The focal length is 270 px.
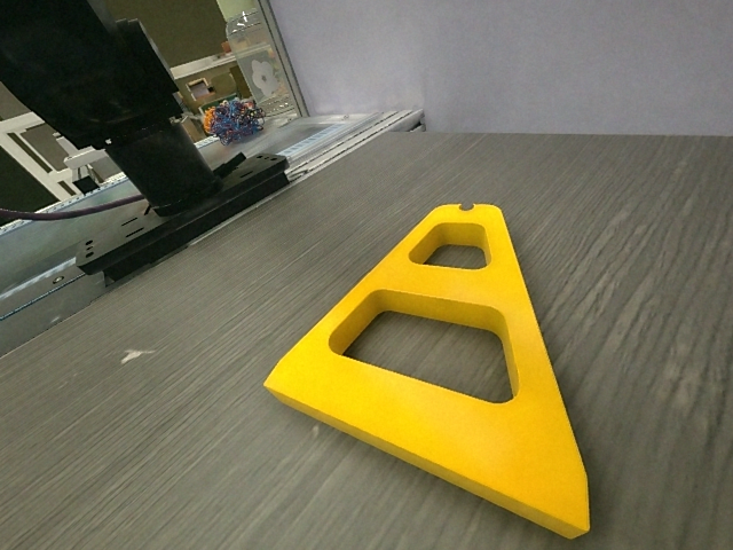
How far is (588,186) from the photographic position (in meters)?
0.161

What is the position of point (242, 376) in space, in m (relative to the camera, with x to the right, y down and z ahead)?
(-0.056, 0.046, 0.124)

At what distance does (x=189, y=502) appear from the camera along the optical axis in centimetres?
9.2

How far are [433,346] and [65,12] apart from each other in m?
0.265

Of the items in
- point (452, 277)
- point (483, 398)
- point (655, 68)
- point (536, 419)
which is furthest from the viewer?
point (655, 68)

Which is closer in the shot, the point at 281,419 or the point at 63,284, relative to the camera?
the point at 281,419

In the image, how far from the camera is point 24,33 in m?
0.151

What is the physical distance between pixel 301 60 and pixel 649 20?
1.567 feet

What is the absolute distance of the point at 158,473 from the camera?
0.101 meters

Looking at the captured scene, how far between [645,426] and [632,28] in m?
0.305

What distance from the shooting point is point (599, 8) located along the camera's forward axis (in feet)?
0.726

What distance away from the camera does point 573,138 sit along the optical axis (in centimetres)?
20.8

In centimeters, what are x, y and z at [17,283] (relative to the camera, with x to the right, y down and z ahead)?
(-35.3, 0.9, 27.7)

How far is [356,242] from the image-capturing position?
180 mm

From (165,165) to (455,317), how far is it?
0.254m

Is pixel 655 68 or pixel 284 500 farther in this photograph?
pixel 655 68

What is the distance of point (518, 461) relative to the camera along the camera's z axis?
65mm
